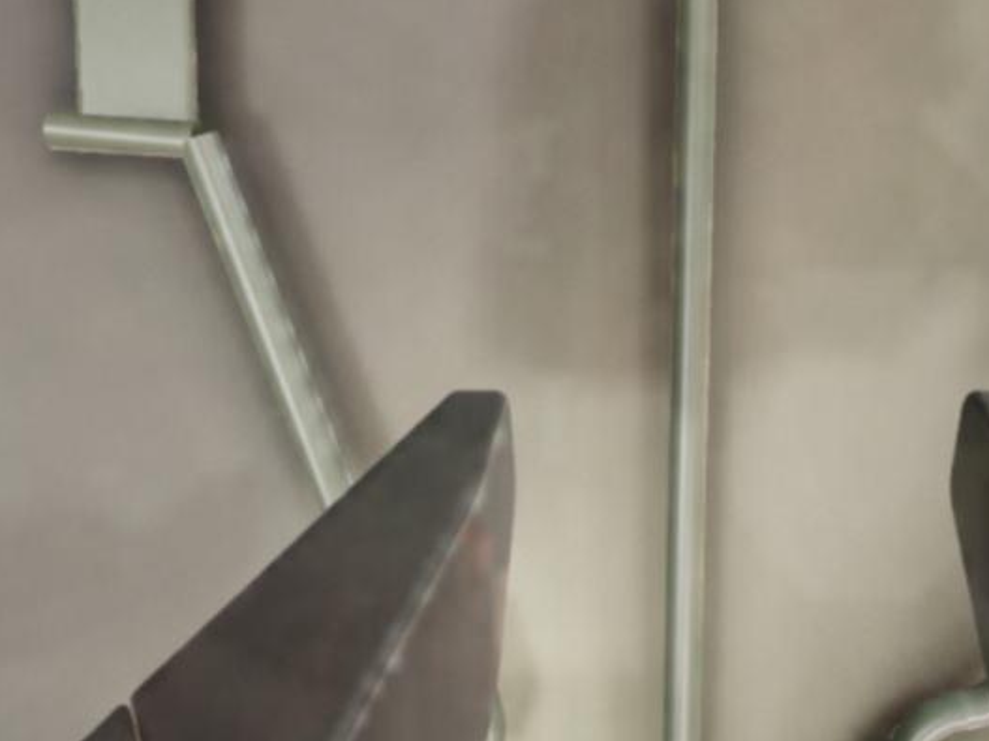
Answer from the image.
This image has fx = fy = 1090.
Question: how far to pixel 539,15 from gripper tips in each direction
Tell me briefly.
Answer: Roughly 25 millimeters left, 1 millimeter up and 108 millimeters forward.

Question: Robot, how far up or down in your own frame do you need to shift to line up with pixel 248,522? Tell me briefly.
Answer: Go 76 millimeters down.

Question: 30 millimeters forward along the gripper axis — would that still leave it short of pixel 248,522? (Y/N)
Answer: Y

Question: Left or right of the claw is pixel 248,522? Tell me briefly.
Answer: Pixel 248,522? left.

